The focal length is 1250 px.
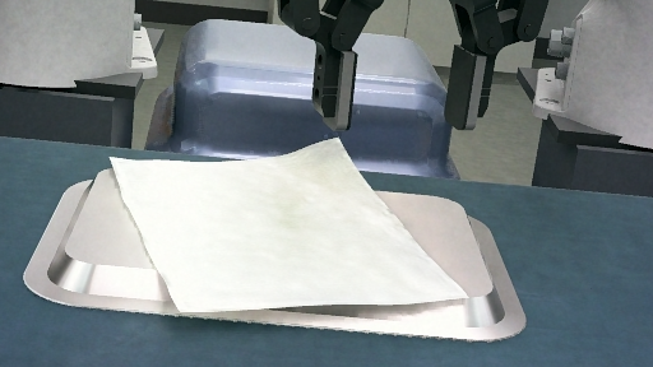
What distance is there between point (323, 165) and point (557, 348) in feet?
0.708

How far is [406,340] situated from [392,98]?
418 mm

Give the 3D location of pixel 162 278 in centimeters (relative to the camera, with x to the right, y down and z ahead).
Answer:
(-8.1, 4.7, 62.0)

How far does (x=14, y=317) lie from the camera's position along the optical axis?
1.934 ft

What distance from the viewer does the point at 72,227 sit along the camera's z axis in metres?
0.669

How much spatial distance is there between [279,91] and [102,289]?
0.406 meters

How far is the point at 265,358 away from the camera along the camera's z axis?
57.8 cm

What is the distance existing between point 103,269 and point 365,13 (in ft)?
0.609

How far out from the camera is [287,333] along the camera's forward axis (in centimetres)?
60.6

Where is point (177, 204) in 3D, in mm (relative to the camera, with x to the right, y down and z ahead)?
(-83, 12, 701)

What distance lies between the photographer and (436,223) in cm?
72.7

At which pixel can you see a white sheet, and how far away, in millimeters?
[327,235], 683 millimeters

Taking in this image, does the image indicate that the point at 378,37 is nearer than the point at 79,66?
No

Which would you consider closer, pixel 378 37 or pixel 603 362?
pixel 603 362

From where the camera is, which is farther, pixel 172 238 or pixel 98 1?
pixel 98 1

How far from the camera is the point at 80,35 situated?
955mm

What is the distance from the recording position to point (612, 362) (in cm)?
61.5

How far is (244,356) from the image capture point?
57.8 cm
